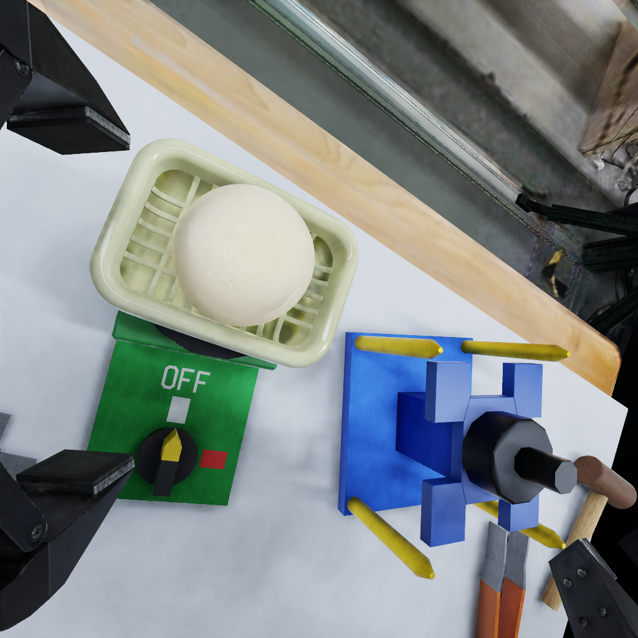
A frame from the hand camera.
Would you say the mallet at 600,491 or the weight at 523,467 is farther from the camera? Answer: The mallet.
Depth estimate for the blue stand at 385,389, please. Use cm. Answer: 38.0 cm.
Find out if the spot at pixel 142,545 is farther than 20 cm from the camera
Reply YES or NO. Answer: YES.
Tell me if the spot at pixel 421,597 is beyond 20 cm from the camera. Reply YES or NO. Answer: YES.
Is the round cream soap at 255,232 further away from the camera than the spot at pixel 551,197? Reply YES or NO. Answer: NO.
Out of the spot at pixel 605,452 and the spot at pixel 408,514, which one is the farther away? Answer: The spot at pixel 605,452.
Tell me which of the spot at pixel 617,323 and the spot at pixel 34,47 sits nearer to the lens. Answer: The spot at pixel 34,47.
